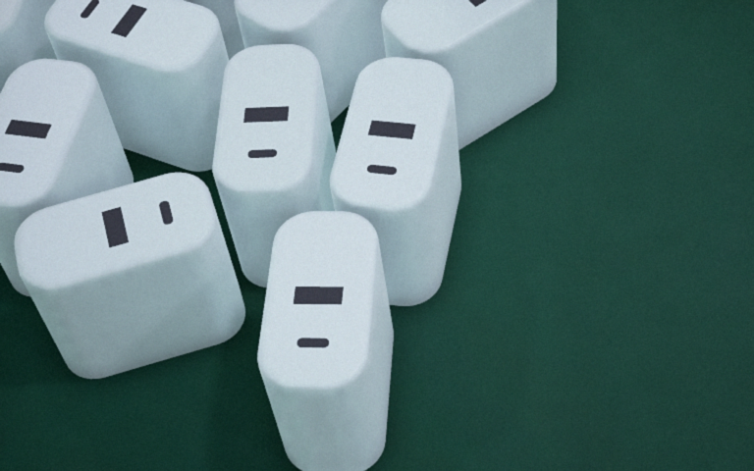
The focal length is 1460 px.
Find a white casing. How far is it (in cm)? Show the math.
Pixel: (143, 297)
Edges: (35, 304), (226, 248)
Apparent size = √((226 − 35)² + (304 − 248)²) = 199 px
Physical size ≈ 4.6 cm
Distance from the camera = focal length × physical size / apparent size = 1460 × 4.6 / 199 = 33.7 cm
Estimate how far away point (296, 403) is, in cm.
31.5
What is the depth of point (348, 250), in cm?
32.9
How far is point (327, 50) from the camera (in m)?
0.385
